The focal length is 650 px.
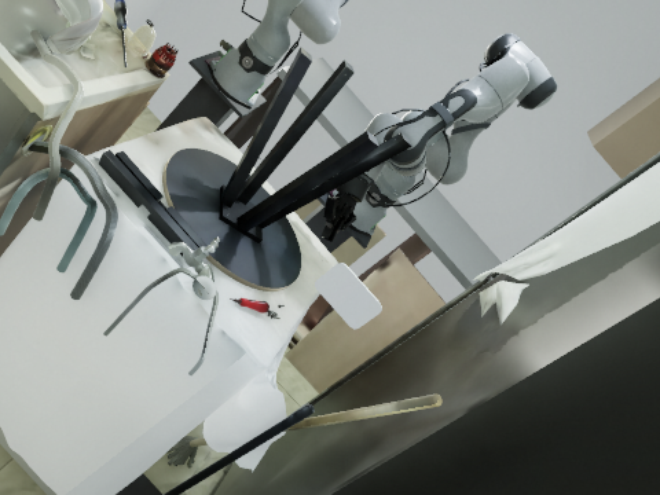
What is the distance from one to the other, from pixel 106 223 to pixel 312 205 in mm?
1419

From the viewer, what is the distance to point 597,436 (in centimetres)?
118.1

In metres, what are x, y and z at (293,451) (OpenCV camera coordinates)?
(-0.102, 0.568, 1.818)

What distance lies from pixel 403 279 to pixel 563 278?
49.41 inches

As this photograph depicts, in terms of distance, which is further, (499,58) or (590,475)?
(499,58)

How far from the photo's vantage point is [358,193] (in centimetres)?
168.5

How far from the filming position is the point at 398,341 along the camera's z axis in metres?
1.91

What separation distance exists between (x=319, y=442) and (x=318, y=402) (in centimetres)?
32.4

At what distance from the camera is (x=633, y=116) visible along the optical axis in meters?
2.48

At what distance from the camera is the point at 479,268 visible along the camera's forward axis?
2.79 meters

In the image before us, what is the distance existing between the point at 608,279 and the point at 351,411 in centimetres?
56.8

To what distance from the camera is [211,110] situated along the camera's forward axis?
2057mm

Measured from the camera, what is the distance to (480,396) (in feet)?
4.09

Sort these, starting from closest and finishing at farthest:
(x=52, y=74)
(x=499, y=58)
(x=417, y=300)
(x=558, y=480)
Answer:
(x=558, y=480) < (x=52, y=74) < (x=499, y=58) < (x=417, y=300)

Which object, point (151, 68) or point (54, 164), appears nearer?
point (54, 164)

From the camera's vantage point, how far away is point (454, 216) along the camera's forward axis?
2996 millimetres

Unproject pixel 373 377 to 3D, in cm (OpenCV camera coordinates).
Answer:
(12.0, 36.2, 183.4)
